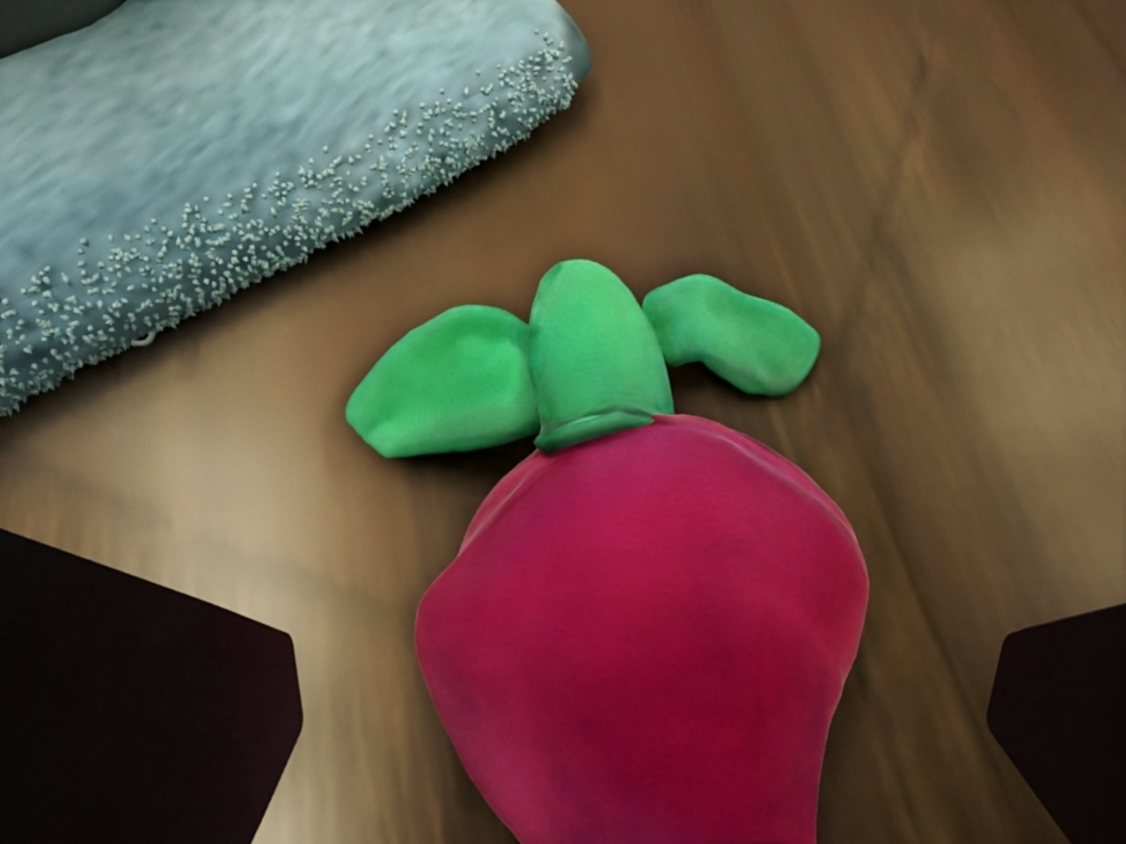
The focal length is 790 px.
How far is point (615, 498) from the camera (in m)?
0.102
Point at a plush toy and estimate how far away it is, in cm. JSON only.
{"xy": [689, 585], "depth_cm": 9.2}
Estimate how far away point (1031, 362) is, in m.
0.159
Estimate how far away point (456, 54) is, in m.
0.149
